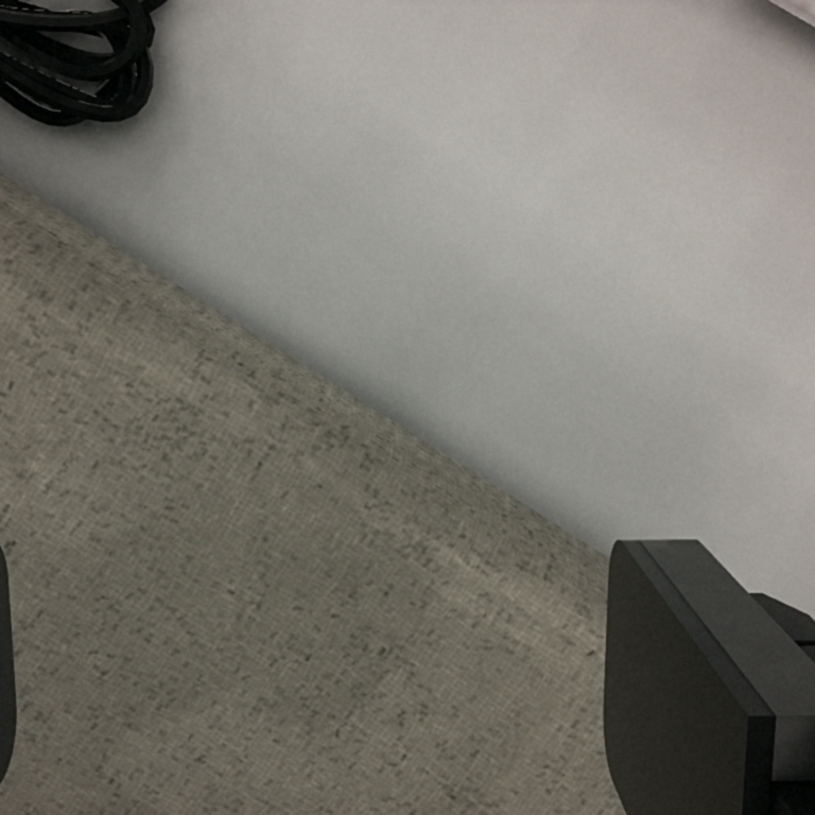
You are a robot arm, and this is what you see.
Query: Is the spot at pixel (807, 51) beyond where the jaws end up after a 20 cm advance along their pointing direction? True or false?
Result: False
Query: left or right of the gripper, the spot at pixel (807, 51)?
Result: right
Query: how far ahead along the gripper direction is the spot at pixel (565, 717)
In cm, please. Just the number.
Result: 9.8
Query: Estimate the straight-line distance from the gripper tips to the spot at pixel (194, 808). In cm, please. Just the number.
Result: 12.4
